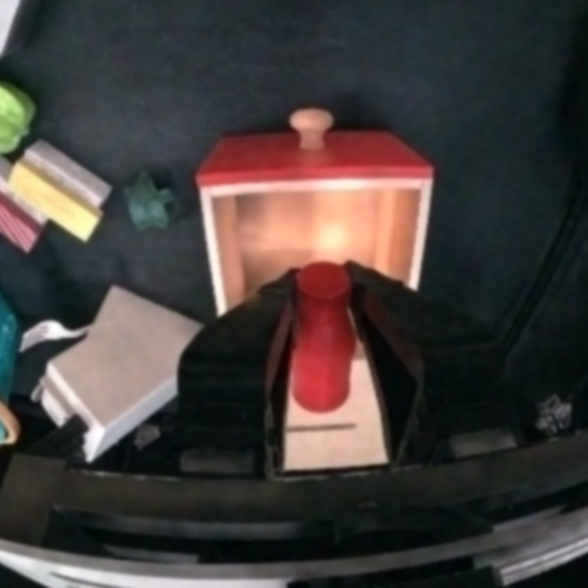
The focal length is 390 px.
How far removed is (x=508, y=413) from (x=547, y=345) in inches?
16.41

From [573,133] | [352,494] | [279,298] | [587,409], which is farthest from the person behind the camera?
[587,409]

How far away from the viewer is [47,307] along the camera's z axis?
0.332m

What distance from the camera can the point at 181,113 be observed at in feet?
0.755

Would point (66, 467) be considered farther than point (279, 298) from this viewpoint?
No

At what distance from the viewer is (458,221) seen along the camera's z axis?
0.289 metres

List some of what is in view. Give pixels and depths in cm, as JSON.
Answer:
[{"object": "red cylinder", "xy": [317, 352], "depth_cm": 14.7}, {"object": "knife block", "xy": [127, 359], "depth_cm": 27.7}]

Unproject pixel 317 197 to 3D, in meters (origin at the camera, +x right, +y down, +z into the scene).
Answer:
(0.016, -0.067, 0.264)

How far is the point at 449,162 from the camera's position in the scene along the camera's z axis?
257 mm

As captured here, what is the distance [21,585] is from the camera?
0.870ft

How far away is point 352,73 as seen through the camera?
21.8 cm

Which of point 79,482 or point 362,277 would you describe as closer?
point 79,482

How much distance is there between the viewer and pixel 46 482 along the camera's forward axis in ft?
0.204

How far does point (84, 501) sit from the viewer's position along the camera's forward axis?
60mm

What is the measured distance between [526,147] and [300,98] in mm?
174

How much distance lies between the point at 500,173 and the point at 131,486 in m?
0.302

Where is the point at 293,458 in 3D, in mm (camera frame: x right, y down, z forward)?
(-1, 135, 302)

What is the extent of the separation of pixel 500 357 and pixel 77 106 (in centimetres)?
27.9
